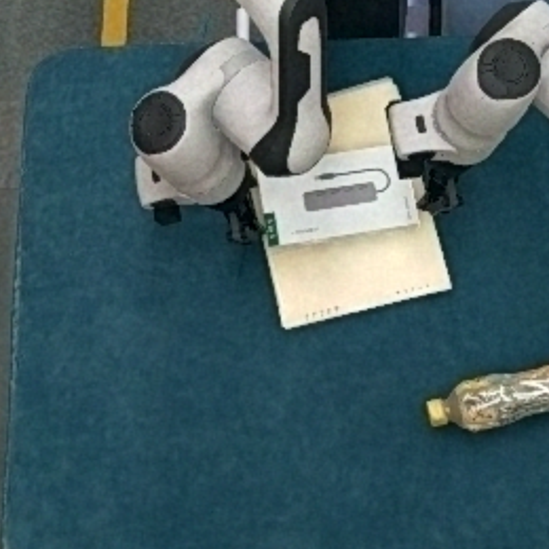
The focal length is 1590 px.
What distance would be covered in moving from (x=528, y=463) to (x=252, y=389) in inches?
13.63

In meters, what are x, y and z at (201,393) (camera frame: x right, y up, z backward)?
(-0.091, -0.148, -1.995)

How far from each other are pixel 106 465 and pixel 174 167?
0.44 m

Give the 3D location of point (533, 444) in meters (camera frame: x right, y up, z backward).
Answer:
(0.311, -0.204, -1.952)

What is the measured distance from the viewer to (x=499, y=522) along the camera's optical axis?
1.93 m

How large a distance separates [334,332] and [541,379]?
0.26 metres

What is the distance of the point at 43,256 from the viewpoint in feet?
6.75

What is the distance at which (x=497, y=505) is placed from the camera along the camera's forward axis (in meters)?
1.94

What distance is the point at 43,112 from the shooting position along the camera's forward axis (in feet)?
6.94

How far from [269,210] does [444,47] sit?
33.0 centimetres

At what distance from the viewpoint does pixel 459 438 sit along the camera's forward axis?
196.0cm

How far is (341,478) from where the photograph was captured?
1.96m

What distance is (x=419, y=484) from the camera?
6.389 ft

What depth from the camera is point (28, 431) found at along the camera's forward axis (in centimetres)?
199.6
